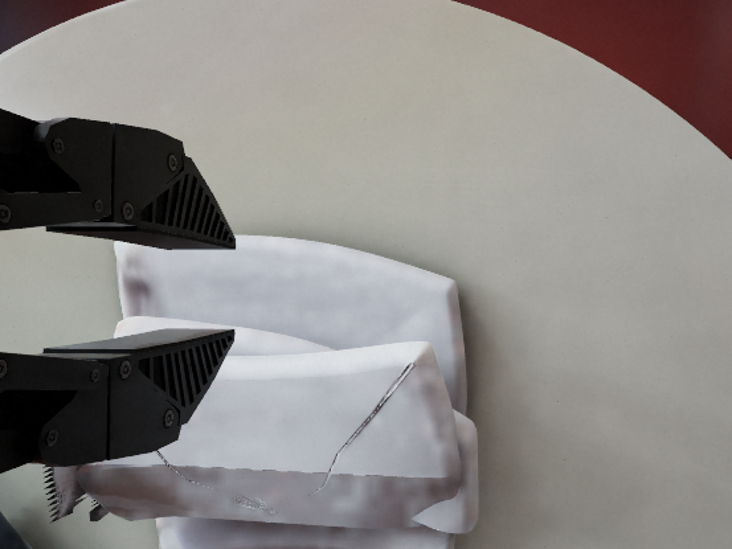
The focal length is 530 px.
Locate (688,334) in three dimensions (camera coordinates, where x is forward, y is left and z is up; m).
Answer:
(0.290, -0.185, -0.034)

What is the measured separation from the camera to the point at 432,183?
0.313 m

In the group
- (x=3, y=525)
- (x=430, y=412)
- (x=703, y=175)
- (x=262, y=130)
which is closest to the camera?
(x=430, y=412)

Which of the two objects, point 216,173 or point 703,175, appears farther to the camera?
point 216,173

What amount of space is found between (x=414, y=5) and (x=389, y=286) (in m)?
0.165

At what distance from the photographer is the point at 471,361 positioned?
1.037 ft

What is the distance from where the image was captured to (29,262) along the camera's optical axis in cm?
36.9

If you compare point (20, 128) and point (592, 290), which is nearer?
point (20, 128)

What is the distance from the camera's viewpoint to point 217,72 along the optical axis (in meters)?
0.334

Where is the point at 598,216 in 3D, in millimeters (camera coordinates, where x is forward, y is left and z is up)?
(295, -134, 34)

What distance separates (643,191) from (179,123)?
28.3 centimetres

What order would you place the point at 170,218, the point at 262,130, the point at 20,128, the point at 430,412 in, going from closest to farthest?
the point at 20,128 → the point at 170,218 → the point at 430,412 → the point at 262,130

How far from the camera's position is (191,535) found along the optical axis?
1.135 feet

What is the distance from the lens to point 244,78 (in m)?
0.331

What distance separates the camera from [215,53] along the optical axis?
13.12 inches

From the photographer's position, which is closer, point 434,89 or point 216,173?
point 434,89

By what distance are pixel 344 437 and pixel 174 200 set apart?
142 mm

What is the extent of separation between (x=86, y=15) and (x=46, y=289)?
0.178 m

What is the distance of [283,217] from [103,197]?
0.206 meters

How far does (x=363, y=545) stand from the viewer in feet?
1.056

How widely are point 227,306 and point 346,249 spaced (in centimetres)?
8.2

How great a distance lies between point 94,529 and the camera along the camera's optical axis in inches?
14.77

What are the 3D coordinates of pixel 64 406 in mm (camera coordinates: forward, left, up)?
(115, 62, -27)
